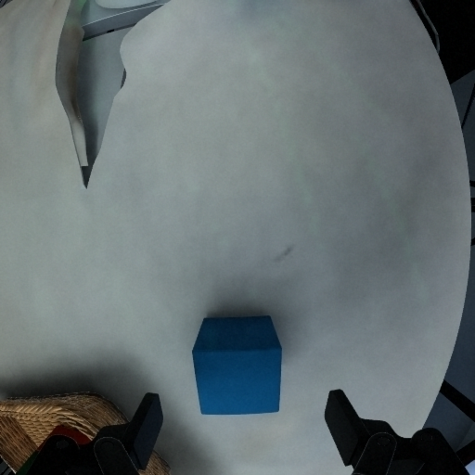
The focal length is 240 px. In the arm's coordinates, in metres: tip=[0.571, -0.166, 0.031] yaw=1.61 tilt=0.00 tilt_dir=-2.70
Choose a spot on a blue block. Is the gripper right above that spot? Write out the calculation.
Blue block: at (232, 386)
Spot straight below the gripper: (243, 387)
Gap right in the image ≈ -0.006 m
Gap up in the image ≈ 0.001 m
Image right, in the arm's axes = (cos(yaw), sin(yaw)) = (cos(1.61), sin(1.61)) = (-0.039, 0.999)
Image up, in the arm's axes = (-sin(yaw), cos(yaw)) = (-0.999, -0.039)
Move = gap right × image right + gap up × image up = -0.006 × (-0.039, 0.999) + 0.001 × (-0.999, -0.039) = (-0.001, -0.006) m
New position = tip + move = (0.571, -0.166) + (-0.001, -0.006) = (0.570, -0.172) m
Distance to move = √((-0.001)² + (-0.006)²) = 0.006 m
Lined up (within 0.02 m)? 0.006 < 0.02, so yes
